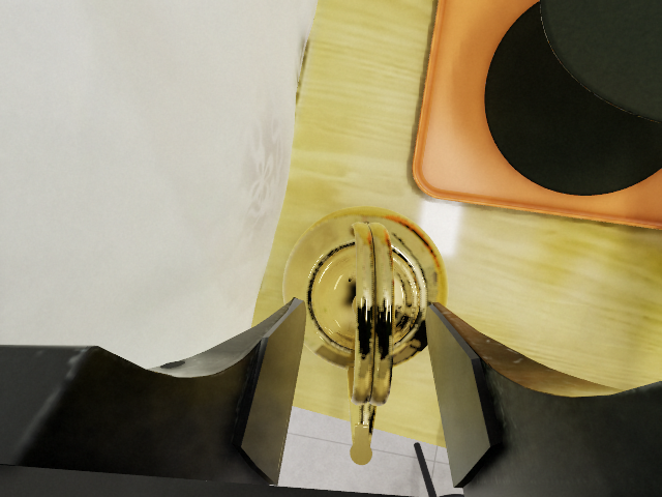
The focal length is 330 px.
How far does the orange tray at pixel <462, 156> sit from the gold teapot at pixel <356, 230>? Answer: 177 millimetres
Could you tell me how far apart point <291, 321> and point <231, 345> really are? Answer: 31 millimetres
Estimate the camera's range to the gold teapot at pixel <356, 230>. Answer: 181 millimetres
